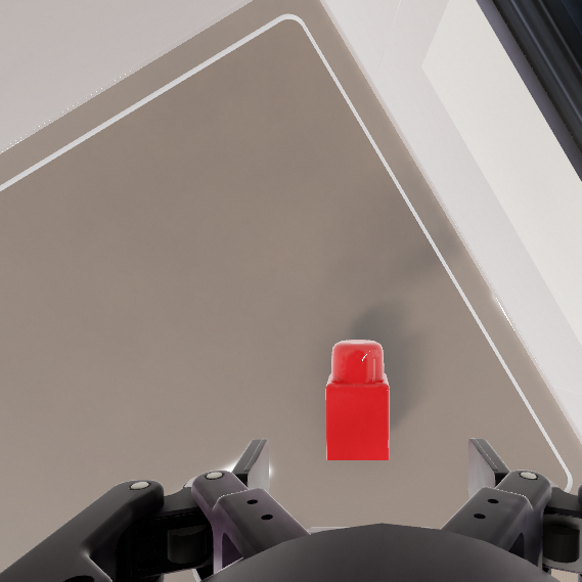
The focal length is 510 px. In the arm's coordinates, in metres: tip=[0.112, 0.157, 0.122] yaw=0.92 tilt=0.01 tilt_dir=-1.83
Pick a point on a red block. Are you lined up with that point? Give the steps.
Red block: at (362, 378)
Going straight down, the gripper lands at: (366, 416)
Offset right in the picture ≈ -0.002 m
Offset up in the picture ≈ 0.017 m
Picture right, in the arm's axes = (cos(yaw), sin(yaw)) = (cos(0.92), sin(0.92)) = (0.606, 0.796)
Picture up, in the arm's axes = (-sin(yaw), cos(yaw)) = (-0.796, 0.606)
Move = offset right × picture right + offset up × picture up = -0.002 × (0.606, 0.796) + 0.017 × (-0.796, 0.606) = (-0.015, 0.009) m
New position = tip + move = (0.112, 0.157) + (-0.015, 0.009) = (0.097, 0.166) m
Distance to move = √((-0.015)² + 0.009²) = 0.017 m
Lined up (within 0.02 m)? 0.017 < 0.02, so yes
